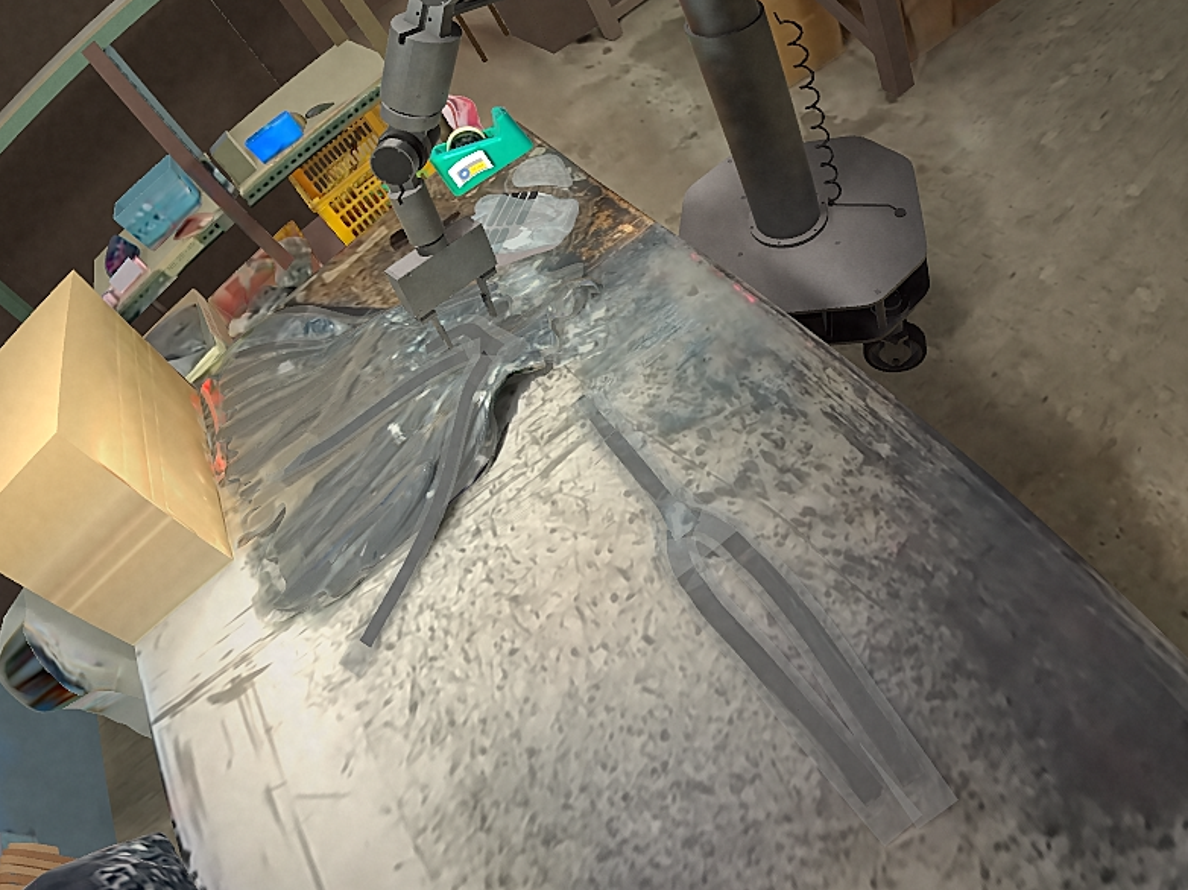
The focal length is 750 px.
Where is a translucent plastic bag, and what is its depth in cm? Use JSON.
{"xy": [517, 222], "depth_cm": 135.0}
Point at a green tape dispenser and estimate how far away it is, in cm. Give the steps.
Pixel: (448, 158)
Edge pixels: (439, 174), (516, 124)
Apparent span = √((516 - 439)² + (174 - 124)²) = 92 px
Physical span ≈ 18.9 cm
Distance = focal length · physical span / apparent span = 750 · 18.9 / 92 = 154.1 cm
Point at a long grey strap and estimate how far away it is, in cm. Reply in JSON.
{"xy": [479, 334], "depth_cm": 118.9}
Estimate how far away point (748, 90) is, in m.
1.310
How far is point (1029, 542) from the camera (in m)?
0.715
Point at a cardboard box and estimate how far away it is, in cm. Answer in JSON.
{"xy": [93, 462], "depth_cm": 96.9}
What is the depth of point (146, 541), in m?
1.100
